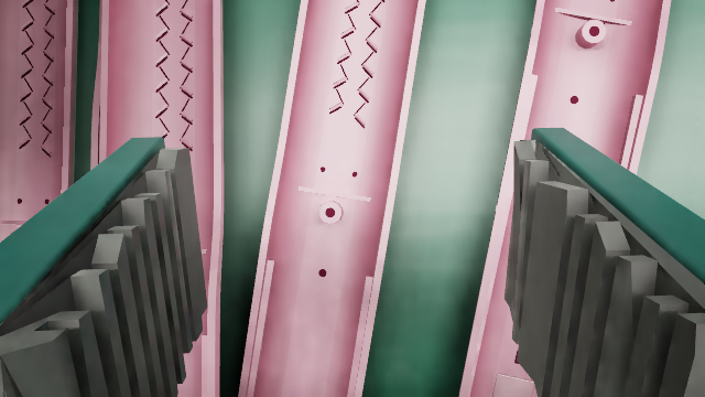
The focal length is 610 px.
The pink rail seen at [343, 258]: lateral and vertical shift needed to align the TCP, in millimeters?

left 0 and down 36

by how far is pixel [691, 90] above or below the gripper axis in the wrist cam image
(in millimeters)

up 3

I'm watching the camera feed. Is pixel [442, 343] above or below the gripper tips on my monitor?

below

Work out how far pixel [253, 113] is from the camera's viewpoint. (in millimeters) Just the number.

154

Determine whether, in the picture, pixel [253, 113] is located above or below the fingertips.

above

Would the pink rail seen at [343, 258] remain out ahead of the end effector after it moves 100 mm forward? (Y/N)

N

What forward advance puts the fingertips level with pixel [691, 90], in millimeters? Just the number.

65

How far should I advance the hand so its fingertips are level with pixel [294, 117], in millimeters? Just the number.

70

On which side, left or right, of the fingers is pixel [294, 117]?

left

